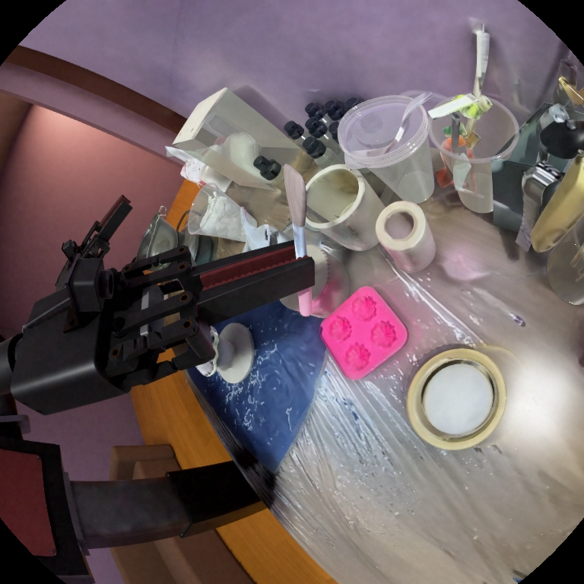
Q1. Give the 3D distance separating the clear plastic cup at (x=364, y=138) and the pink handled brush at (x=295, y=180). [metres] A rough figure will do. Reply in plain English.
A1. Approximately 0.14 meters.

Q2. Depth to the pink silicone flower mold tray at (x=362, y=324), please. [metres] A rough figure will do. Reply in plain English.
A2. Depth: 0.27 meters.

Q3. Is the pink handled brush at (x=295, y=180) farther from the camera than the clear plastic cup at (x=364, y=138)?
A3. No.

Q4. Depth estimate for the spot at pixel (x=142, y=334), please. [metres] A rough figure will do. Reply in plain English.
A4. Estimated at 0.13 meters.

Q5. distance from camera to the spot at pixel (x=297, y=385) in metres? A rough figure will do. Reply in plain English.
A5. The depth is 0.31 meters.

Q6. Distance from the spot at pixel (x=297, y=385) to the pink silicone flower mold tray at (x=362, y=324) in metres? A rough figure will do. Reply in plain English.
A6. That's roughly 0.12 meters.

